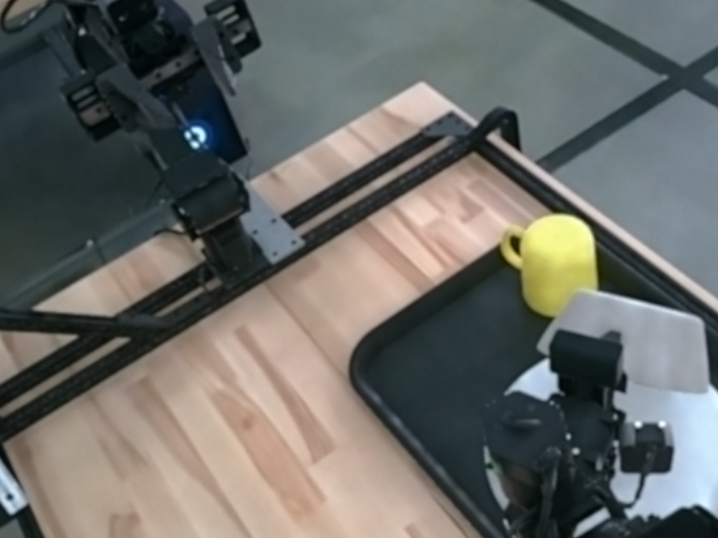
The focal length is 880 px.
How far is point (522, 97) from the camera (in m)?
2.601
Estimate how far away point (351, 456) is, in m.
0.968
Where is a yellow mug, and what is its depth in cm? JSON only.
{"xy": [543, 255], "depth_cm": 96.9}
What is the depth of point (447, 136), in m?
1.229
